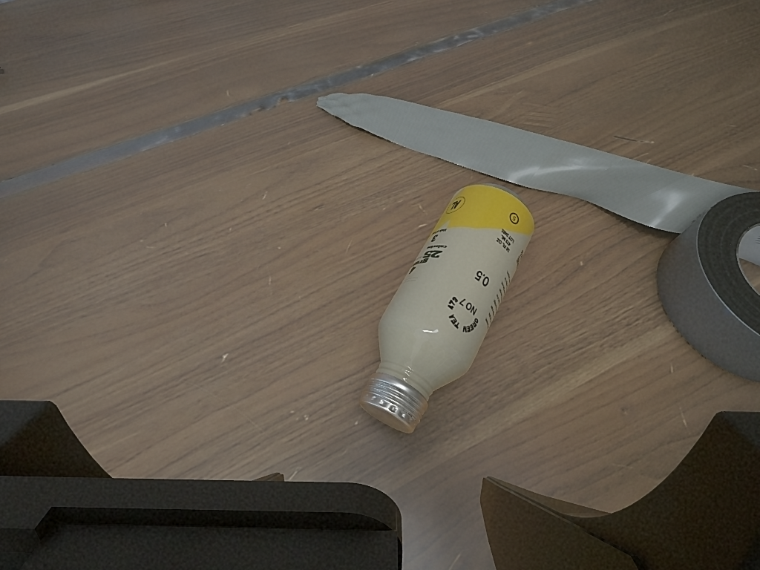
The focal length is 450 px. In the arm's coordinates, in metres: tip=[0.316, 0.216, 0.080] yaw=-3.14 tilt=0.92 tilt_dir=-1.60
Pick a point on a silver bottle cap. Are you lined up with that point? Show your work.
Silver bottle cap: pixel (395, 395)
Where the gripper would land if lowered vertically: (373, 498)
Offset right in the picture ≈ 0.010 m
Offset up in the picture ≈ 0.052 m
Picture right, in the arm's axes = (cos(yaw), sin(yaw)) = (cos(-3.14), sin(-3.14)) = (-1.000, -0.002)
Picture up, in the arm's axes = (-sin(yaw), cos(yaw)) = (0.002, -1.000)
Move = offset right · picture right + offset up · picture up = 0.010 · (-1.000, -0.002) + 0.052 · (0.002, -1.000) = (-0.010, -0.052) m
Goal = tip + move = (0.316, 0.216) + (-0.010, -0.052) = (0.306, 0.164) m
Length of the move = √((-0.010)² + (-0.052)²) = 0.053 m
Lined up (within 0.02 m)? 0.053 ≥ 0.02, so no
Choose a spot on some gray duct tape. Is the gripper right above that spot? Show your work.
Gray duct tape: pixel (708, 231)
Where the gripper would land if lowered vertically: (373, 498)
Offset right in the picture ≈ 0.234 m
Offset up in the picture ≈ 0.176 m
Picture right, in the arm's axes = (cos(yaw), sin(yaw)) = (cos(-3.14), sin(-3.14)) = (-1.000, -0.002)
Picture up, in the arm's axes = (-sin(yaw), cos(yaw)) = (0.002, -1.000)
Move = offset right · picture right + offset up · picture up = 0.234 · (-1.000, -0.002) + 0.176 · (0.002, -1.000) = (-0.234, -0.176) m
Goal = tip + move = (0.316, 0.216) + (-0.234, -0.176) = (0.082, 0.040) m
Length of the move = √((-0.234)² + (-0.176)²) = 0.293 m
Lined up (within 0.02 m)? 0.293 ≥ 0.02, so no
